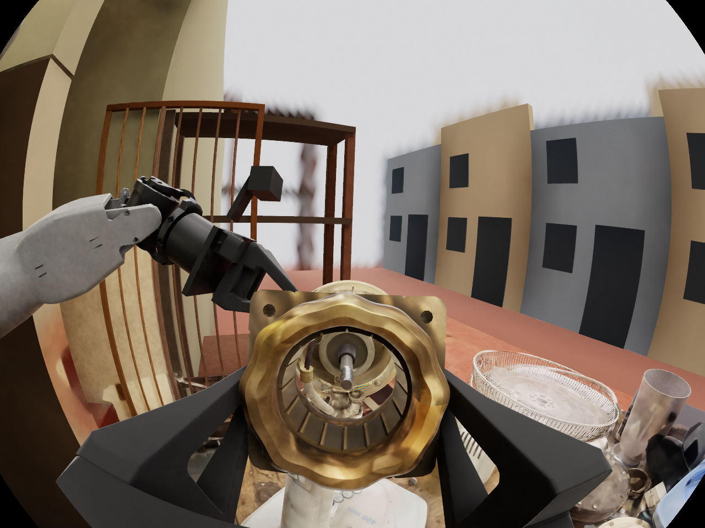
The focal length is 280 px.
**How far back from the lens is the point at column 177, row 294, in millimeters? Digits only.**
1243

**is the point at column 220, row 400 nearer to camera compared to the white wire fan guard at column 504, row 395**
Yes.

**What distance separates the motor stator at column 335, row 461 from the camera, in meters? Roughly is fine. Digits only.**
0.08

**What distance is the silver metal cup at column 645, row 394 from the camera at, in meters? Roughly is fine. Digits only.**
0.27

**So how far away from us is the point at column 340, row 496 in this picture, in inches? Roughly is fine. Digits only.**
12

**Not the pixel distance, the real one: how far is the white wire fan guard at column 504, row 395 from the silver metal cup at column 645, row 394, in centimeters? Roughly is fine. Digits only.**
29

